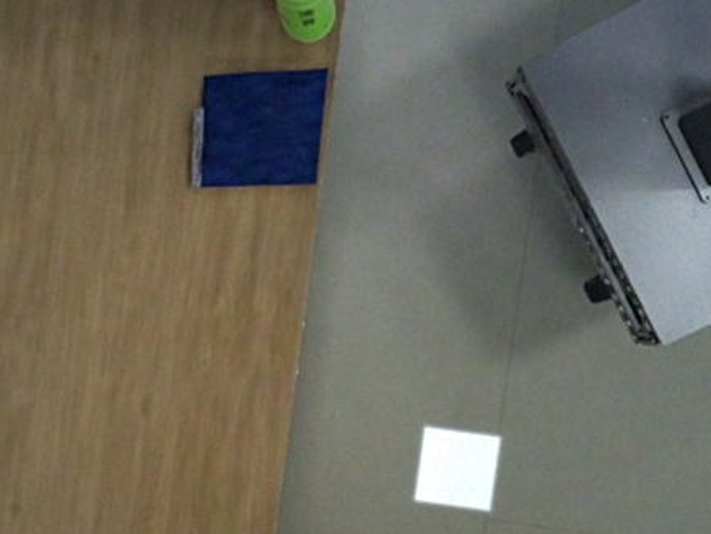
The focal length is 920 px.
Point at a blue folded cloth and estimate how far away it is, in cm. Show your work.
Pixel: (231, 134)
Opposite edges: (193, 127), (322, 127)
Span in the image = 322 − 193 = 129 px
Physical span ≈ 17.4 cm
Distance = focal length × physical span ÷ span in the image = 920 × 17.4 ÷ 129 = 124.1 cm
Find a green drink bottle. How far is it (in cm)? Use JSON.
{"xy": [305, 4], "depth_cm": 107.9}
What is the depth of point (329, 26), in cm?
119.1
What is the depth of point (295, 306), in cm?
125.9
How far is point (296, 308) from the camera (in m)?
1.26
